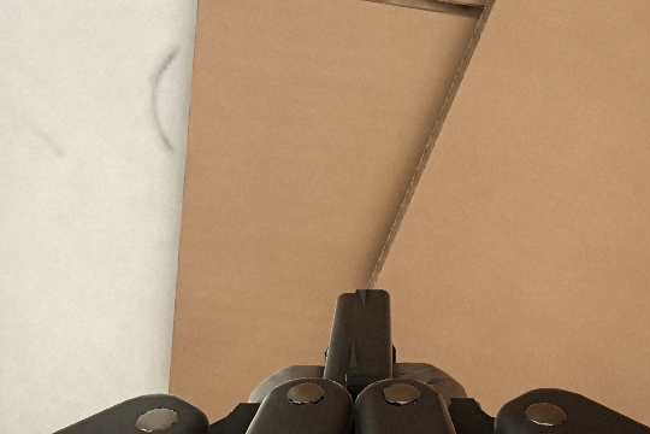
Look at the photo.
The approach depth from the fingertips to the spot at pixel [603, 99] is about 8.2 cm.
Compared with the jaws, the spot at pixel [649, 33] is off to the right.
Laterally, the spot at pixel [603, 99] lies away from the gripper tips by 7.0 cm to the right.
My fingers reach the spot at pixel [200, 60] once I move 5.3 cm to the left, 4.9 cm up and 8.9 cm forward.
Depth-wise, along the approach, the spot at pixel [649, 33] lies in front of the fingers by 8.3 cm.
